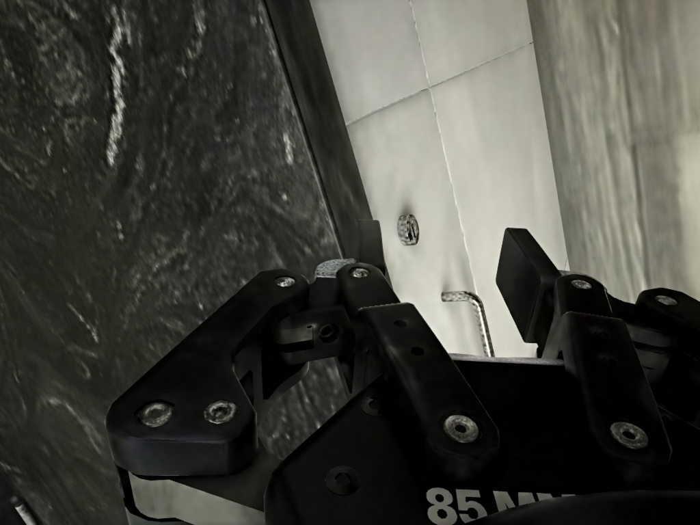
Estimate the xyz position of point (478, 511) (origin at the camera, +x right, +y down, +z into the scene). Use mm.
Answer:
(18, 34, 68)

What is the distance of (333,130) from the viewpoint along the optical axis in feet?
0.827

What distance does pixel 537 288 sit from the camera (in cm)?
13.7

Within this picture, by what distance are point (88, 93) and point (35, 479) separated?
0.513m

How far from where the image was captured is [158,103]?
25.9 centimetres

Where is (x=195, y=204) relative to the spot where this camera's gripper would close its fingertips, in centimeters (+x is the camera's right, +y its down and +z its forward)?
(-11.7, -2.7, 10.4)

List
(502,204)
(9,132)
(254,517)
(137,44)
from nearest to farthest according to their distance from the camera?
(254,517) → (137,44) → (9,132) → (502,204)

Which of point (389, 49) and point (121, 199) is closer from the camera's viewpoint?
point (121, 199)

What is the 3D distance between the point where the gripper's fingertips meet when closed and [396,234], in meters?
0.153

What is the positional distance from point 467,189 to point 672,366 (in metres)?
0.349

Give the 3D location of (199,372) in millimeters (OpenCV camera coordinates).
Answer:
(-27, 20, 90)

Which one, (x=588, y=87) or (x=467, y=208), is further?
(x=588, y=87)

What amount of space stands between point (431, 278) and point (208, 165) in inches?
7.22

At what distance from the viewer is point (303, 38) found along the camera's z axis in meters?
0.236

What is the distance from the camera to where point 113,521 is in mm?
530

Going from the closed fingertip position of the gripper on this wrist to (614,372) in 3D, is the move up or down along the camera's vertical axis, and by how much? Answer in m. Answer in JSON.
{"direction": "down", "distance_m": 0.024}

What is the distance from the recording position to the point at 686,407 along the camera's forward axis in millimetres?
120

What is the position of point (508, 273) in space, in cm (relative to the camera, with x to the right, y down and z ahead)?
(5.1, 0.4, 16.1)

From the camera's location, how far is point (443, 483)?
7.3 cm

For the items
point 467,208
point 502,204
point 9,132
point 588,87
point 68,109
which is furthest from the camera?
point 588,87

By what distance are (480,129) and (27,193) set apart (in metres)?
0.407

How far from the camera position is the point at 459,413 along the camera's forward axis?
0.257 feet

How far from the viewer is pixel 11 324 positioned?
441 millimetres

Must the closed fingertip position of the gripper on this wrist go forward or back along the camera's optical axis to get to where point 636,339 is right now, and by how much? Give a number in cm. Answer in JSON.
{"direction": "back", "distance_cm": 5.2}

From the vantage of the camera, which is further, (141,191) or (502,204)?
(502,204)

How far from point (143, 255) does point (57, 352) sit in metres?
0.179

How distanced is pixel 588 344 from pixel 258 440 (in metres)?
0.065
